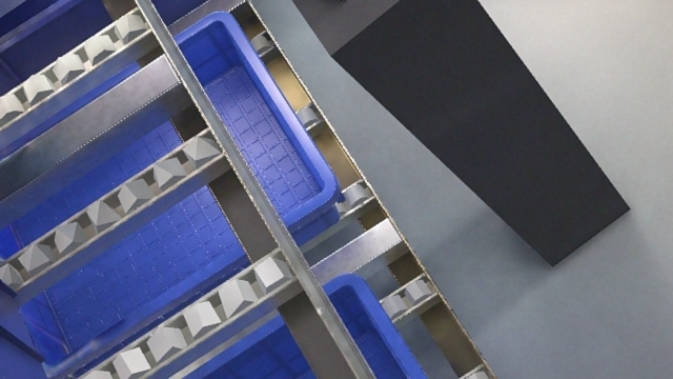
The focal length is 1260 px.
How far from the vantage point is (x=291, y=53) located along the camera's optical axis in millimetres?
2160

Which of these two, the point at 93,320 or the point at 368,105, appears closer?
the point at 93,320

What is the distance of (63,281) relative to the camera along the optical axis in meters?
1.843

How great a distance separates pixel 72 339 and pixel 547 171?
71.5 centimetres

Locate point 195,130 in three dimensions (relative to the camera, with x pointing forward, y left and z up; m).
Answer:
(1.270, 0.142, 0.060)

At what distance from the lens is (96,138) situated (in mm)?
1219

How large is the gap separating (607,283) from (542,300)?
9.7cm

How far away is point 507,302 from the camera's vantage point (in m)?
1.859

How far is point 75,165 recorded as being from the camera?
123.5 cm

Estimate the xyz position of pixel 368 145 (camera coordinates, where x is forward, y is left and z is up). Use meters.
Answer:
(2.040, -0.052, 0.070)

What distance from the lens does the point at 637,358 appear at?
69.04 inches

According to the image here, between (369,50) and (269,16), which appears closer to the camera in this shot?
(369,50)

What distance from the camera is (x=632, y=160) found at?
1.846 meters

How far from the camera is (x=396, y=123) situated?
2.031 metres

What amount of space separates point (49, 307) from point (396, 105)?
75.6 cm

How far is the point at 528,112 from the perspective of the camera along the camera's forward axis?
1451mm

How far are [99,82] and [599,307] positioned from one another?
83.8 centimetres

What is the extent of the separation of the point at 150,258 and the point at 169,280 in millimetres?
48

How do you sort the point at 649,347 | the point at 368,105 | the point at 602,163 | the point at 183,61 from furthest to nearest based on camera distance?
the point at 368,105
the point at 602,163
the point at 649,347
the point at 183,61

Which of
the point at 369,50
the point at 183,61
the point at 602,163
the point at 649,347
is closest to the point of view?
the point at 369,50

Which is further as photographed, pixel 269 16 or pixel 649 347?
pixel 269 16

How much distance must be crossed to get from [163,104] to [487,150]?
0.423 metres

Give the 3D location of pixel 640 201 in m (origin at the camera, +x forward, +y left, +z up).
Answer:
(1.821, -0.439, -0.017)
